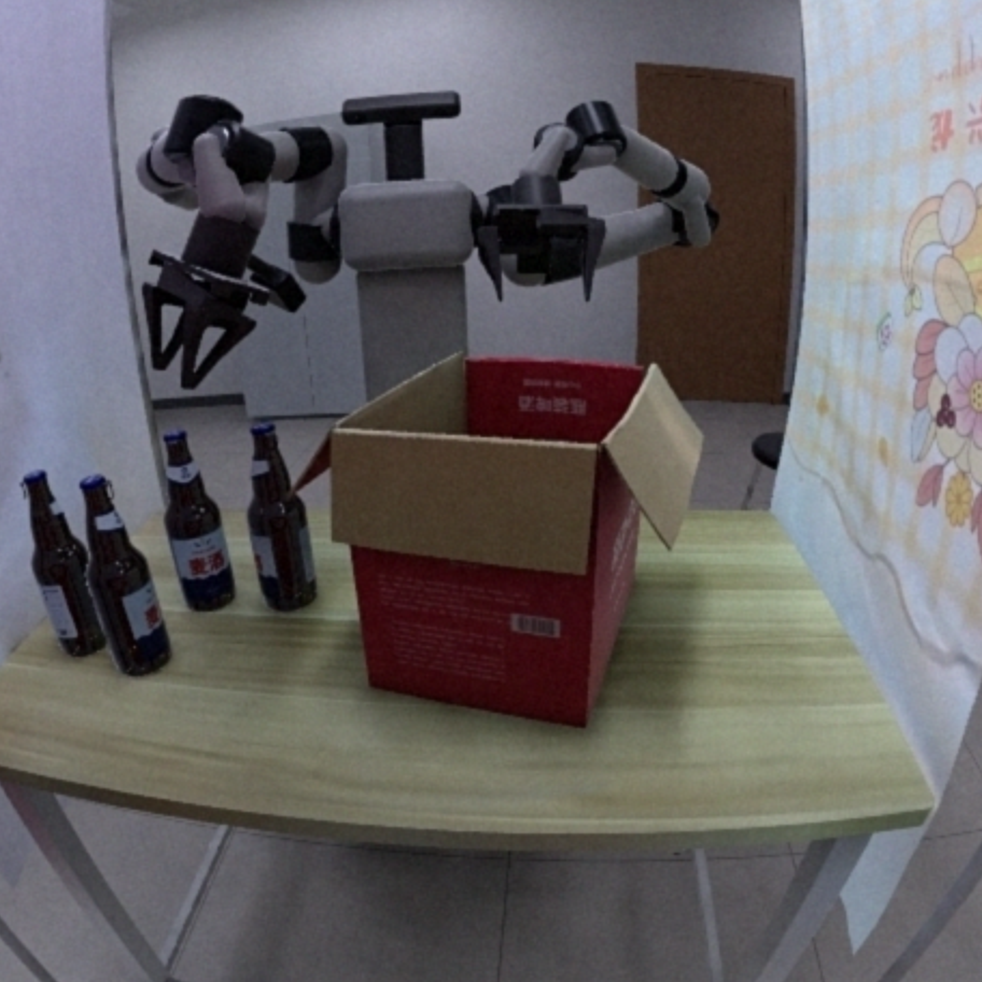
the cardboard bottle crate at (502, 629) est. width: 13.7 in
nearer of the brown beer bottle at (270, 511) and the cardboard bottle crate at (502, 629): The cardboard bottle crate
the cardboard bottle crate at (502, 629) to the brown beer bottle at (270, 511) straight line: 12.4 in
